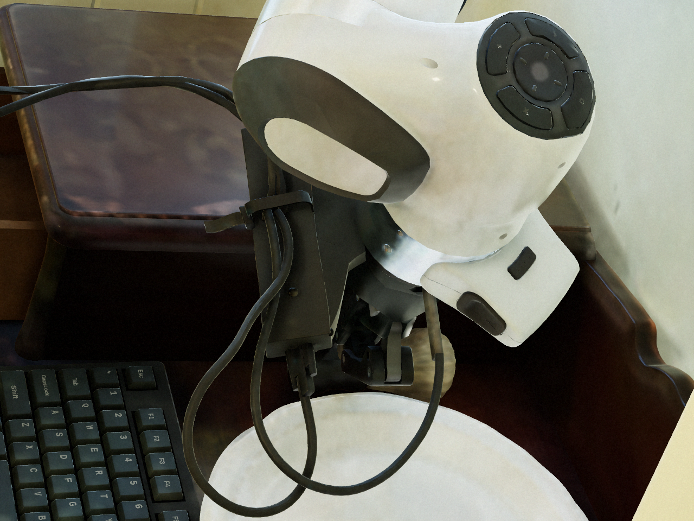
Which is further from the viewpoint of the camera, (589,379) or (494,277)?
(589,379)

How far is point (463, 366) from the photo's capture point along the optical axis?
1.504 metres

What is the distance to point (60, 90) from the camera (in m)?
1.238

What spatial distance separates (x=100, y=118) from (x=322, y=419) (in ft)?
0.806

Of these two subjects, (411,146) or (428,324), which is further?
(428,324)

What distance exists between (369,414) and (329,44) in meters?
0.345

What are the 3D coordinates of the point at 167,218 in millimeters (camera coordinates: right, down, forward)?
(-112, -26, 1351)

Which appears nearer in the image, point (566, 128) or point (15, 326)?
point (566, 128)

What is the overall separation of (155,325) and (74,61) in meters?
0.191

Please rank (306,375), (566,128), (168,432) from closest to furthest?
1. (566,128)
2. (306,375)
3. (168,432)

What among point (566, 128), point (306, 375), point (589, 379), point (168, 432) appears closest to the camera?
point (566, 128)

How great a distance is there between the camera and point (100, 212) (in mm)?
1335

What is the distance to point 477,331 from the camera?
1.489m

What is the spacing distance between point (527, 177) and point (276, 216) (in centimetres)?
16.6

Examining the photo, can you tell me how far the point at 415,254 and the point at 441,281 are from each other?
24mm

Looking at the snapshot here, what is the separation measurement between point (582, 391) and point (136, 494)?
0.328 m

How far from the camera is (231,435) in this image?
1.391 metres

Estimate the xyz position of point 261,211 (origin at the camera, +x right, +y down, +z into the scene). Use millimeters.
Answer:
(-48, -27, 1212)

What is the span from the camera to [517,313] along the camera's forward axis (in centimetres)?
119.9

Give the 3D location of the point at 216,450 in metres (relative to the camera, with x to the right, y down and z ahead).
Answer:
(-0.082, 0.120, 1.376)

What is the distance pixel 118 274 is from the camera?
136.9 centimetres

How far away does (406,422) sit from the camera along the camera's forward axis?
4.515ft

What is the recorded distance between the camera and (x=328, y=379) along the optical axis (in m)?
1.418
